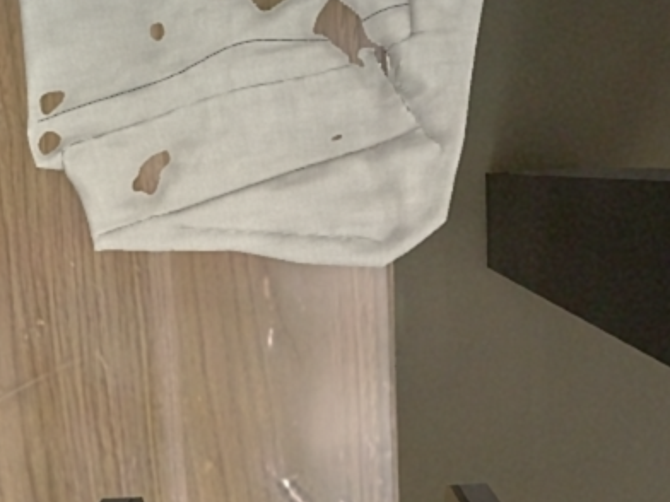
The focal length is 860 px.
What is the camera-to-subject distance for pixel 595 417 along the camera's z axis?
133.5 centimetres

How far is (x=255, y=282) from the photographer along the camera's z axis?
42.0cm

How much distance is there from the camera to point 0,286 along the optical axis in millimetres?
415

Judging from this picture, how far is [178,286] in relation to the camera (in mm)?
418

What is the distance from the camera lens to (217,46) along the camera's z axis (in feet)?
1.319

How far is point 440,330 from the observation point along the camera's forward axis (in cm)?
131.1

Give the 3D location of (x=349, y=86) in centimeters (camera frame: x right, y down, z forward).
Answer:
(0.6, -7.6, 40.7)

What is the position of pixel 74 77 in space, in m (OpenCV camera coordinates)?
(-0.123, -0.081, 0.404)

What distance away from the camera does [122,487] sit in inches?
16.81

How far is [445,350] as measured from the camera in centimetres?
131.5

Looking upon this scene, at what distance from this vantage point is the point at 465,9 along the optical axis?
1.346ft

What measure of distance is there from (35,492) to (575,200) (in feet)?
2.039

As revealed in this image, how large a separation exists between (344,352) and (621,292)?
410 millimetres

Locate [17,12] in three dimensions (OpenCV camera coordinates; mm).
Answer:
(-148, -110, 403)
